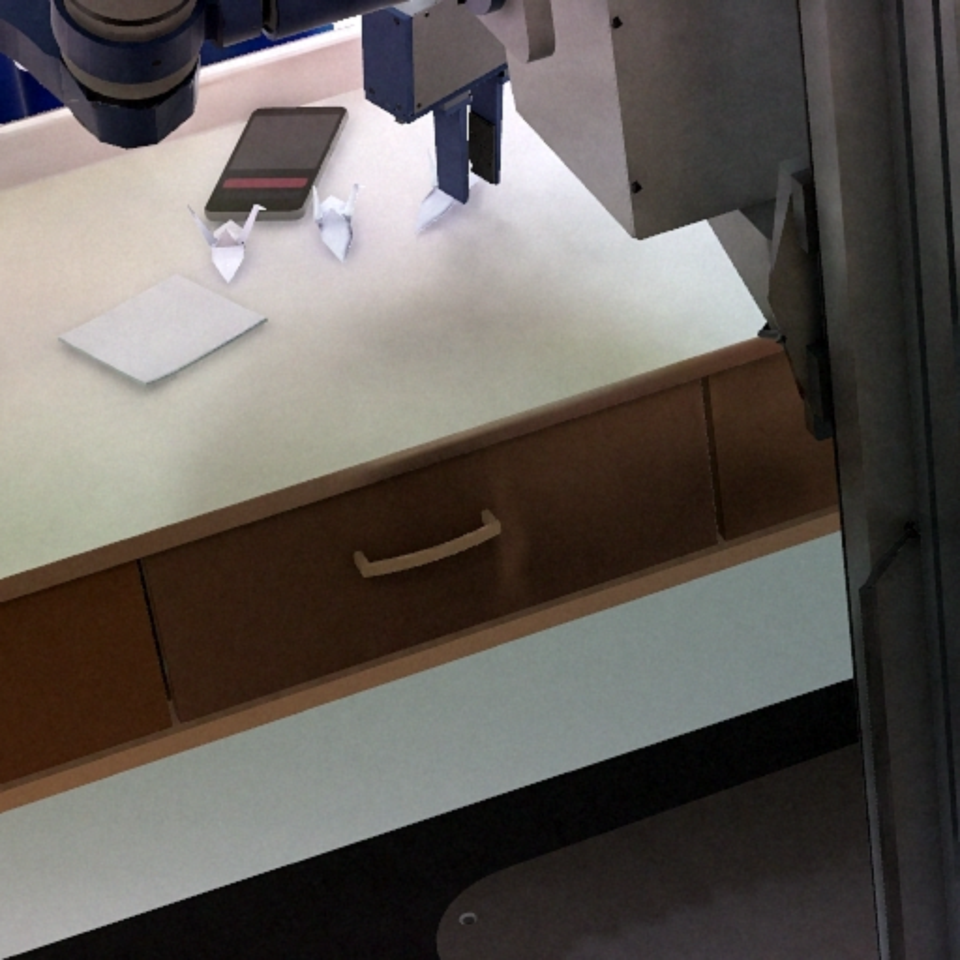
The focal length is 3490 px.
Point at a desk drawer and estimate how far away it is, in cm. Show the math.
Position in the image: (351, 552)
Edge pixels: (159, 641), (708, 458)
Size in the image = √((708 - 159)² + (641 - 458)²) = 579 px
Physical size ≈ 38.5 cm
Depth = focal length × physical size / size in the image = 3490 × 38.5 / 579 = 232.1 cm
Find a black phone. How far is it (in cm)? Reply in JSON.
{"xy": [280, 175], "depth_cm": 251.8}
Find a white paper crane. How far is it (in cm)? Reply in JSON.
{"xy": [225, 250], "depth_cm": 243.2}
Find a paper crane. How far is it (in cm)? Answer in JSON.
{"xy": [334, 218], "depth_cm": 244.7}
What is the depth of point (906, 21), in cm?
169.5
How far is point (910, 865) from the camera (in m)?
2.02
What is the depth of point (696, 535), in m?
2.35
